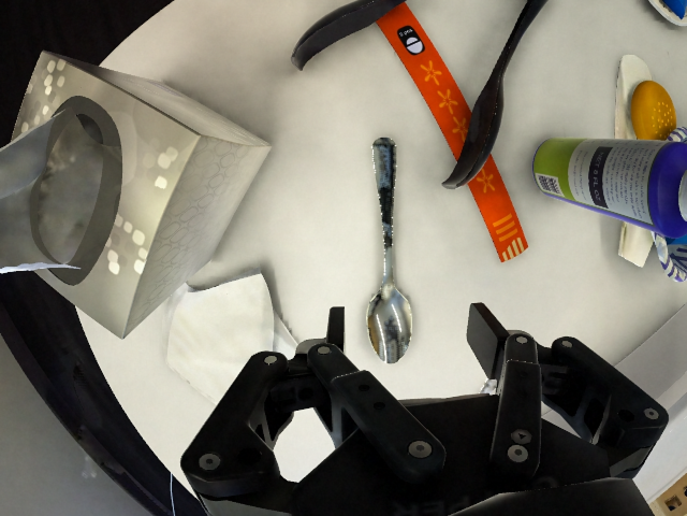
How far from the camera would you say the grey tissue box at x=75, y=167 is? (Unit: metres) about 0.140 meters
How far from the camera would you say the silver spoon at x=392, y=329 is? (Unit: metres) about 0.280 meters
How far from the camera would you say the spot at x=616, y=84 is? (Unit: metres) about 0.214 meters
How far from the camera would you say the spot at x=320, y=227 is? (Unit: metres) about 0.262 meters
